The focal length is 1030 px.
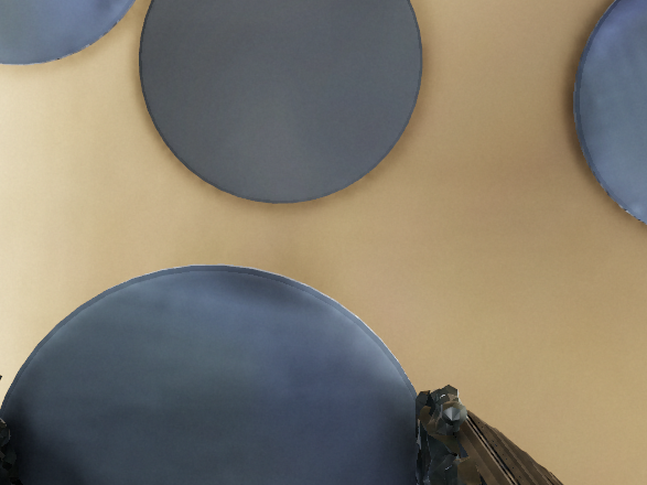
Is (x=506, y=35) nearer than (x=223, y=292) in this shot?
No

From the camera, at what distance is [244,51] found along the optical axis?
0.480 feet

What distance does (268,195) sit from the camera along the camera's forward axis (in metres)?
0.148

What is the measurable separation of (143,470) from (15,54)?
0.077 metres

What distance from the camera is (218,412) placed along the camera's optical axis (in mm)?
91

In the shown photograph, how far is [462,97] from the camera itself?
0.150 meters

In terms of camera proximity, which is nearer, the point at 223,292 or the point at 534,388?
the point at 223,292

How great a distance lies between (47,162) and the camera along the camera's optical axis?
0.490 feet

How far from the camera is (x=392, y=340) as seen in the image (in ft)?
0.499

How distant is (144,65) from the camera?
0.146m

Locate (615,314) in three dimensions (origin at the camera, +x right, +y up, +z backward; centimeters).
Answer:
(4.3, -1.1, -15.2)

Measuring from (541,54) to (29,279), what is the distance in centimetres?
8.1

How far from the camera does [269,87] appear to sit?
0.147 m

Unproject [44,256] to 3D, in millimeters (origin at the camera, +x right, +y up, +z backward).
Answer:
(-41, -2, -150)

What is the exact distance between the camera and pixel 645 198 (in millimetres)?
149

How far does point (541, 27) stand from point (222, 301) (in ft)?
0.262

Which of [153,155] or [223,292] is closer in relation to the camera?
[223,292]

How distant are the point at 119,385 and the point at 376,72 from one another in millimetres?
72

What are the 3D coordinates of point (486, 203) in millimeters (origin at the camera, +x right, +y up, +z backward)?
(24, 6, -151)

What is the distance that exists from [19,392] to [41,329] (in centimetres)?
6.3
